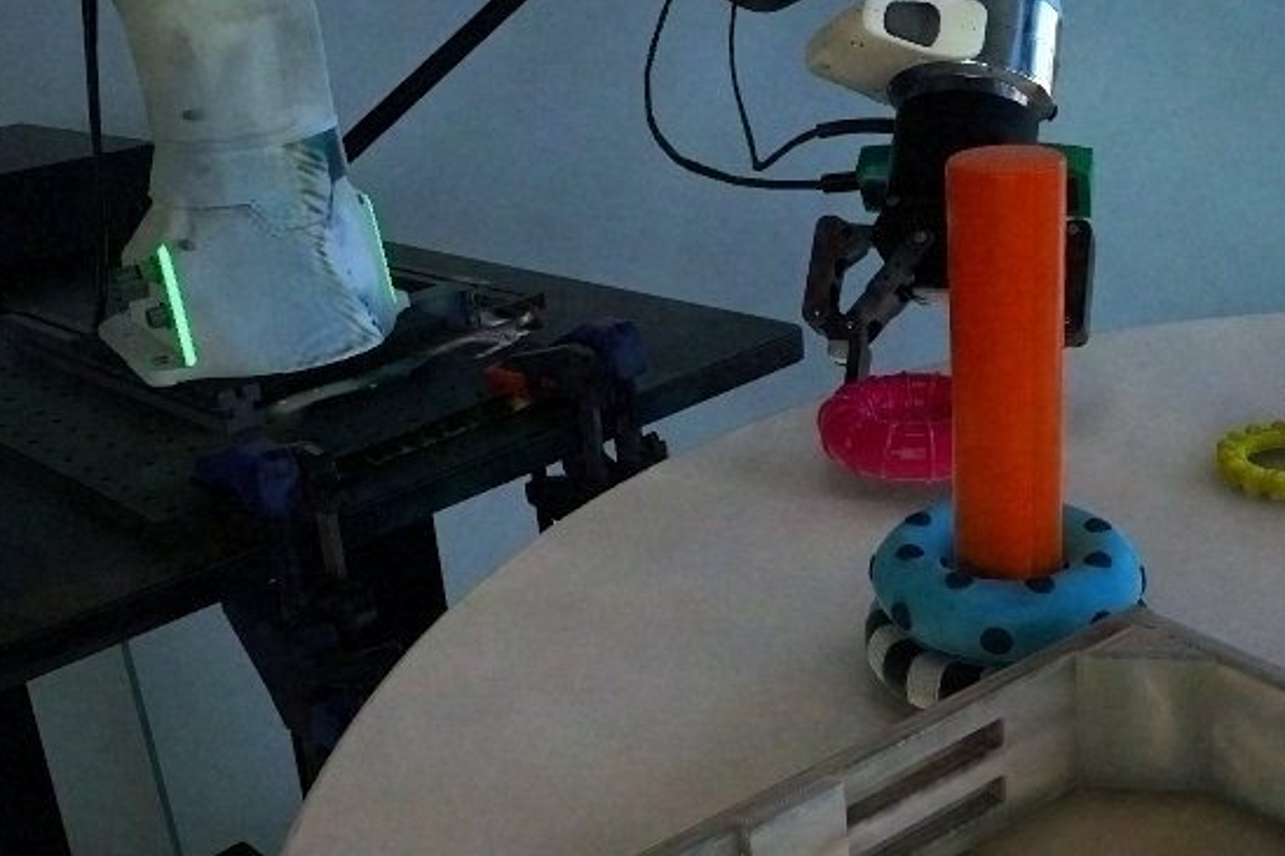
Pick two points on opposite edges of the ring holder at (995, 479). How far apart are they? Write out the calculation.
Real span ≈ 3.7 cm
Opposite edges: (952, 363), (1062, 363)
Span in the image = 1062 − 952 = 110 px
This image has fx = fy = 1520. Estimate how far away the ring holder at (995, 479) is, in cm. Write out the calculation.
Depth = focal length × real span ÷ span in the image = 1520 × 3.7 ÷ 110 = 51.1 cm
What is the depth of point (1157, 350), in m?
0.874
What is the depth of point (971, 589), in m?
0.522
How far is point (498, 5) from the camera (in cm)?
145.8
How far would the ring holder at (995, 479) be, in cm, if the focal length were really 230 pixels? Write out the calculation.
Depth = focal length × real span ÷ span in the image = 230 × 3.7 ÷ 110 = 7.7 cm
